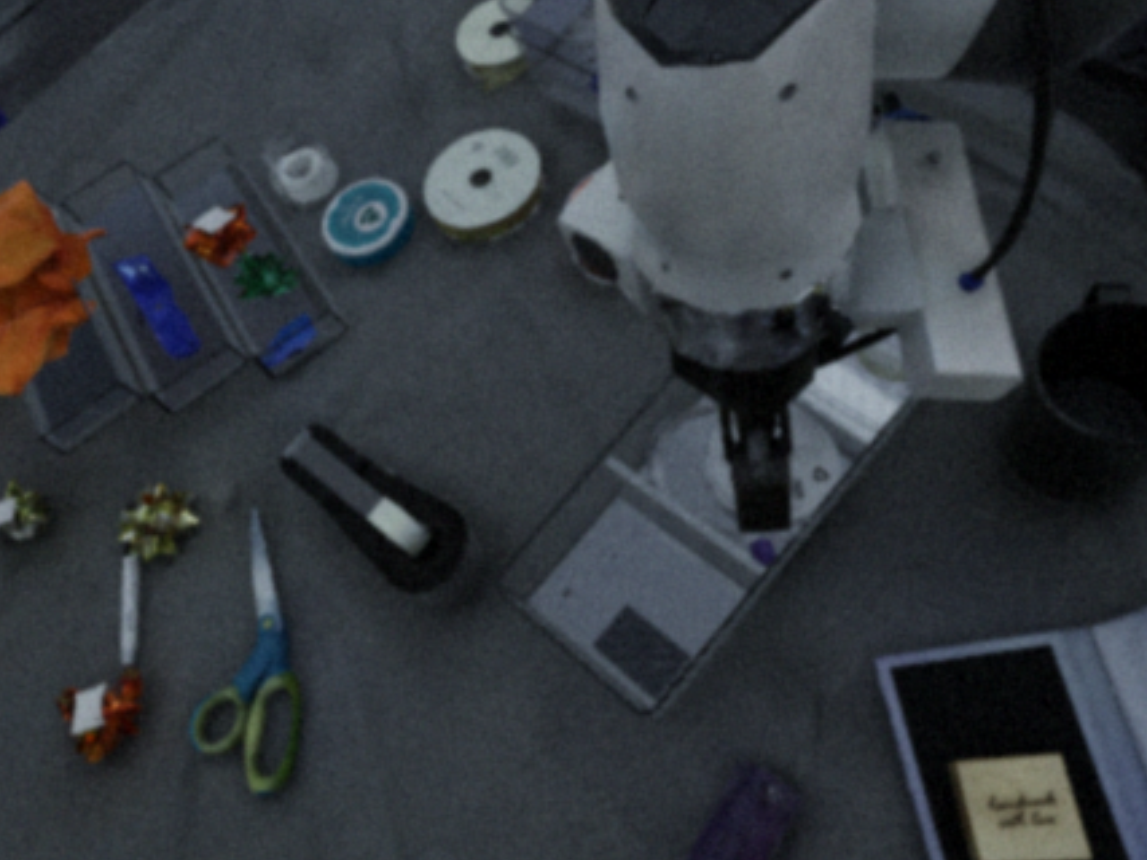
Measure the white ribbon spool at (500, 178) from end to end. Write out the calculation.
Actual size ≈ 9.7 cm
Edges: (432, 213), (539, 160)
Apparent size = sqrt((539 - 432)^2 + (213 - 160)^2) = 119 px
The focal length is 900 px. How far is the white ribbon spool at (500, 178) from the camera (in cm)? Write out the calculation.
Depth = focal length * actual size / apparent size = 900 * 9.7 / 119 = 73.4 cm
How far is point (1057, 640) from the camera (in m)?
0.50
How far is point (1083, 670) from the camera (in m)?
0.50
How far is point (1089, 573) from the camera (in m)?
0.52
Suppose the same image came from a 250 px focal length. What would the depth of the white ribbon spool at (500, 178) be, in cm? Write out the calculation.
Depth = focal length * actual size / apparent size = 250 * 9.7 / 119 = 20.4 cm
